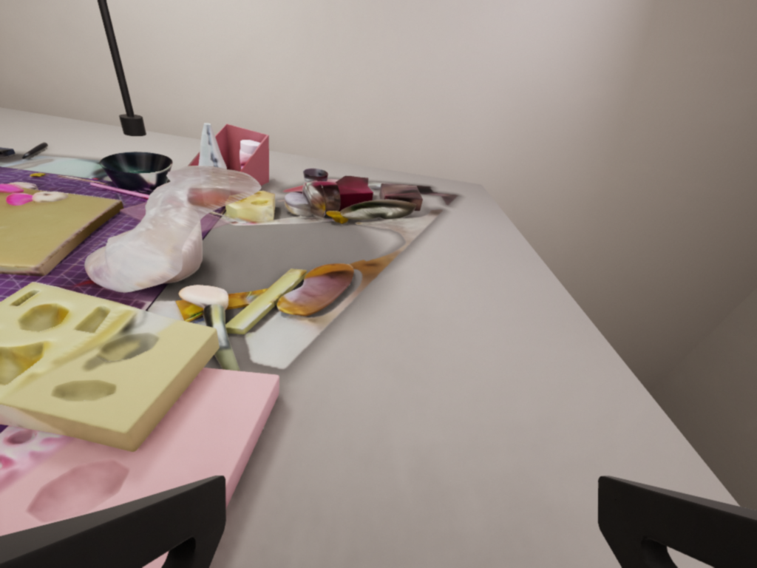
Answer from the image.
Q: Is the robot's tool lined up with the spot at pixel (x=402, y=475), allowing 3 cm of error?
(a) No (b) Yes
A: (a)
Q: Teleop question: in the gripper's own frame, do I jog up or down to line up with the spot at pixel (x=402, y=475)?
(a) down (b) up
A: (a)
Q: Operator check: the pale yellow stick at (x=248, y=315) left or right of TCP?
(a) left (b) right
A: (a)
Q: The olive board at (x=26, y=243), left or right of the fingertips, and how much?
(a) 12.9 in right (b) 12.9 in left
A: (b)
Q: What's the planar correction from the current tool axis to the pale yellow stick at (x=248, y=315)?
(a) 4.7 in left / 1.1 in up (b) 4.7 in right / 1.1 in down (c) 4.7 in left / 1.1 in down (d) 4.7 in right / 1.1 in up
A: (a)
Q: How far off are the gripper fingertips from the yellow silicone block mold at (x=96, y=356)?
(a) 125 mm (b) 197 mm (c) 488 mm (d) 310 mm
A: (b)
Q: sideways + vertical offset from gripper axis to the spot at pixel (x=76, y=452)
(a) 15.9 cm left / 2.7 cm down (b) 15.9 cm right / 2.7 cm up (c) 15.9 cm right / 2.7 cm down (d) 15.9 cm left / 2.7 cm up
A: (a)
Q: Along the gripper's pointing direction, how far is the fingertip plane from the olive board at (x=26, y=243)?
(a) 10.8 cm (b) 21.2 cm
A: (b)
